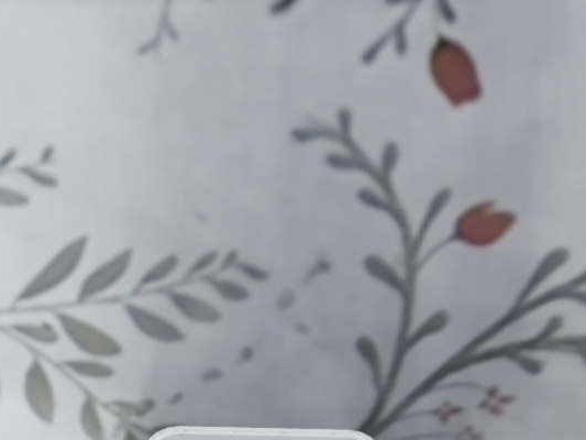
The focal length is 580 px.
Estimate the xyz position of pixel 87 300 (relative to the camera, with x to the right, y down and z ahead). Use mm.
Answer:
(-32, 13, 91)

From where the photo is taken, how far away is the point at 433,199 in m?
0.089

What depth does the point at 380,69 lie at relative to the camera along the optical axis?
0.086 m

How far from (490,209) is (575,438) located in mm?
42

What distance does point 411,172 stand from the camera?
0.088 m

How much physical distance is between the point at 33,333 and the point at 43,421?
0.015m

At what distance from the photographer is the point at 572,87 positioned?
86 mm

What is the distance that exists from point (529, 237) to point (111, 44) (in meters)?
0.069

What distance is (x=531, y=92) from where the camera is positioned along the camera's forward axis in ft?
0.284

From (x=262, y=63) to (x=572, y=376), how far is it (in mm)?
70

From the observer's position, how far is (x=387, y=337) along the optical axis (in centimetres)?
9.3

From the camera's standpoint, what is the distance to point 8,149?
0.087 m

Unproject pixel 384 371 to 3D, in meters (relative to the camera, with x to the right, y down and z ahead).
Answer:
(0.015, 0.024, 0.094)

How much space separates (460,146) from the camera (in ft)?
0.288

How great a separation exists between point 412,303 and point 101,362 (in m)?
0.051

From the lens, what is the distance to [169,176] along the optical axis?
88mm

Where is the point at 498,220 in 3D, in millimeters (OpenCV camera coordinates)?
(32, 0, 90)

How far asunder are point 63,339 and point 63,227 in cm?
1.8
